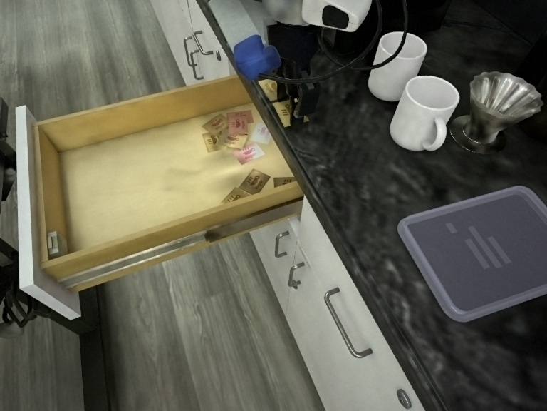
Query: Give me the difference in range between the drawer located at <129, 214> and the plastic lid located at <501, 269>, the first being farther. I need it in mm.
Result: Depth difference is 221 mm.
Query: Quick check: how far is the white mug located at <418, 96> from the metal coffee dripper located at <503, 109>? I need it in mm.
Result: approx 136 mm
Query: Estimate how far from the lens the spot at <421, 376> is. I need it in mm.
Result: Looks like 395 mm.
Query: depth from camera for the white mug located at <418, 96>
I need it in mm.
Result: About 570 mm.
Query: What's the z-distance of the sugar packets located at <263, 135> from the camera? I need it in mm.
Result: Looks like 799 mm.
